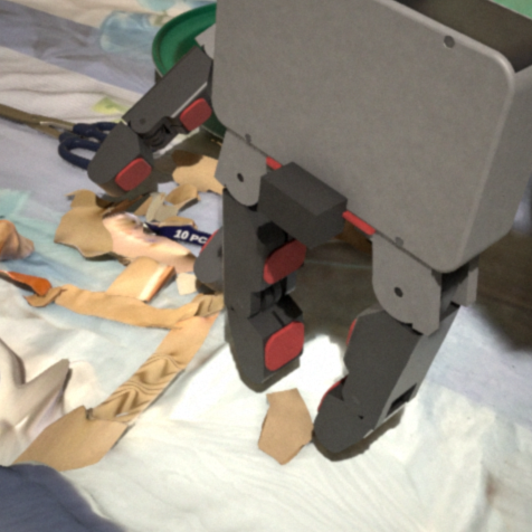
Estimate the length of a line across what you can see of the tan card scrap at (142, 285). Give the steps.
Real size ≈ 3.4 cm
Endpoints: (127, 266), (153, 297)
Apparent size = √((153 - 127)² + (297 - 266)²) = 40 px
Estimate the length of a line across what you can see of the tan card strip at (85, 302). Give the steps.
Real size ≈ 13.1 cm
Endpoints: (29, 295), (189, 317)
Apparent size = √((189 - 29)² + (317 - 295)²) = 162 px
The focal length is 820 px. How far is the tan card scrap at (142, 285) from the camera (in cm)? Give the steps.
Distance from the camera = focal length · real size / apparent size = 820 · 3.4 / 40 = 69.7 cm
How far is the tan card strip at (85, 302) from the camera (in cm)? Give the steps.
Distance from the camera = focal length · real size / apparent size = 820 · 13.1 / 162 = 66.3 cm
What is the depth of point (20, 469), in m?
0.51
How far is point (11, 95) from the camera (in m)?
0.93
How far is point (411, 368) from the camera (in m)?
0.45
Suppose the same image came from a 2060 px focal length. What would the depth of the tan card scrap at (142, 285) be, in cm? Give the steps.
Distance from the camera = focal length · real size / apparent size = 2060 · 3.4 / 40 = 175.1 cm
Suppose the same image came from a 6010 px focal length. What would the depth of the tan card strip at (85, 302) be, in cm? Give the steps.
Distance from the camera = focal length · real size / apparent size = 6010 · 13.1 / 162 = 486.0 cm
